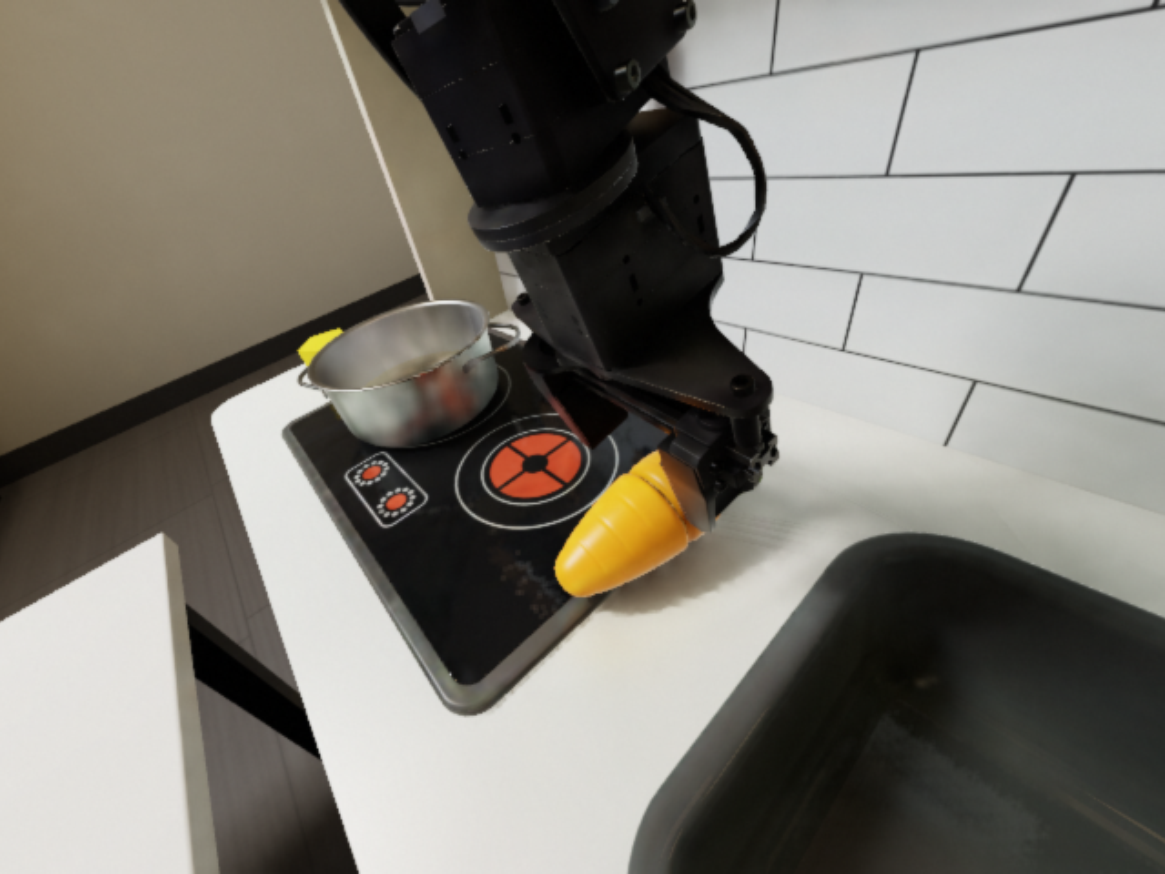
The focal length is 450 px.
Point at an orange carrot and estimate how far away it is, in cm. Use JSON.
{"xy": [596, 552], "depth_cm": 16.1}
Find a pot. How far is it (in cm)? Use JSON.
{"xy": [397, 376], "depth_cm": 35.4}
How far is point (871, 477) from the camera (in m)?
0.20
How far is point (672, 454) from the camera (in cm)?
11.4
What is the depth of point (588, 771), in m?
0.14
